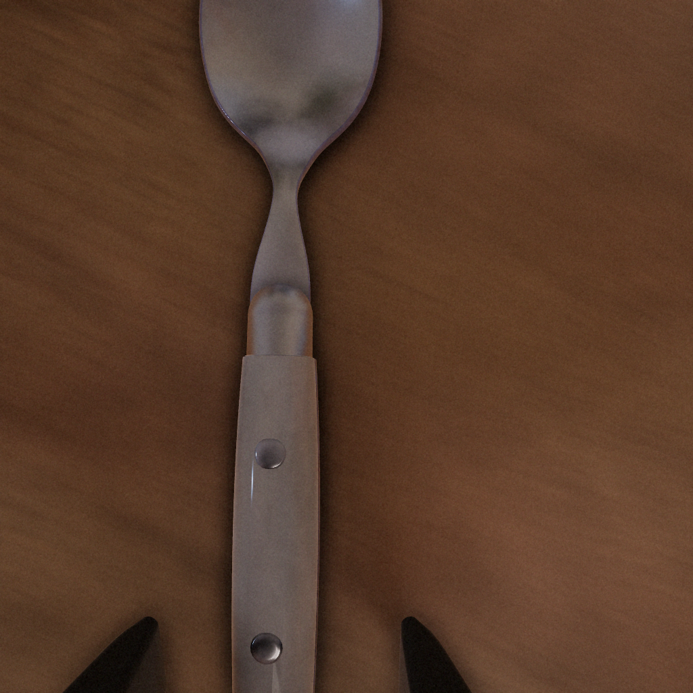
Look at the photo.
I'd like the distance from the camera to the spoon near column 331, row 60. (Unit: cm) Just the number.
11.7

From where this photo was taken, how far away is the surface at column 671, row 166 (cm)? Just the number.
11.9

Guess how far the surface at column 21, row 285 is from the lens. (Unit: cm) Just the number.
11.7

depth from camera for the surface at column 234, row 348
(Unit: cm) Just the number.
11.6

Say how far the surface at column 408, row 175 is from the spoon near column 331, row 60. (Unit: cm) Just the number.
2.7

Compute the norm of the vector from the surface at column 681, row 518 to the surface at column 234, row 348. (Unit: cm) Just the number.
9.2

Can you measure the surface at column 21, row 285 to the surface at column 671, row 166 (cm)? Just the number.
13.0

Work out how far the surface at column 62, row 462 is from the camera's viewpoint. (Unit: cm) Just the number.
11.5

